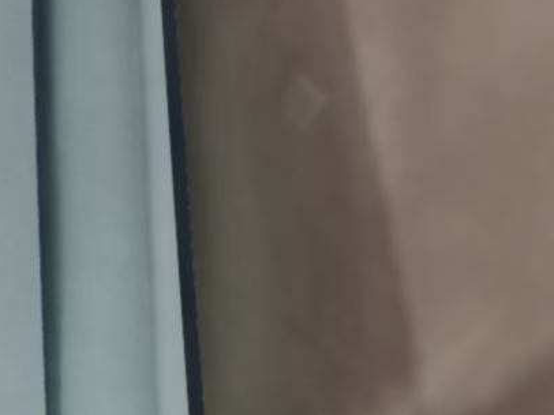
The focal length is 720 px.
Comparing how far the spot at column 51, row 311 and the spot at column 416, row 305 are from the camera, the farther is the spot at column 51, row 311.
The range from the camera to the spot at column 294, row 407 is 3.7 inches.
The vector from the spot at column 511, row 277 to the spot at column 51, row 311 has a length of 2.6 inches.
The distance separating the spot at column 156, row 60 and the spot at column 416, row 305 is roughly 1.6 inches.
